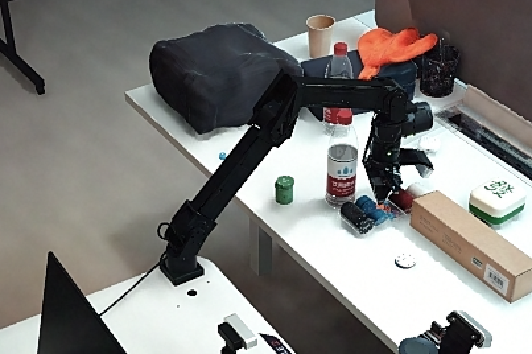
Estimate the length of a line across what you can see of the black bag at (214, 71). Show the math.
Physical span ≈ 29.8 cm
Endpoints: (171, 108), (262, 31)
Span in the image = √((262 - 171)² + (108 - 31)²) = 119 px
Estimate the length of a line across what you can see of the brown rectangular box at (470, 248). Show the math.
Physical span ≈ 9.1 cm
Endpoints: (459, 264), (488, 227)
Span in the image = √((488 - 459)² + (264 - 227)²) = 47 px
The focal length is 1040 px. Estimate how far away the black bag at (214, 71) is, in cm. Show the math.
Distance = focal length × physical span / span in the image = 1040 × 29.8 / 119 = 260.4 cm
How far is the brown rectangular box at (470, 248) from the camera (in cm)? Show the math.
Distance = focal length × physical span / span in the image = 1040 × 9.1 / 47 = 201.4 cm
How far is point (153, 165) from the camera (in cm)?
367.6
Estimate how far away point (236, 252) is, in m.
3.297
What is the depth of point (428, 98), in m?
2.557
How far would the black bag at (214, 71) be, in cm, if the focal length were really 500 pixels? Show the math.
Distance = focal length × physical span / span in the image = 500 × 29.8 / 119 = 125.2 cm
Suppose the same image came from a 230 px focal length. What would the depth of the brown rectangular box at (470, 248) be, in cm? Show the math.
Distance = focal length × physical span / span in the image = 230 × 9.1 / 47 = 44.5 cm
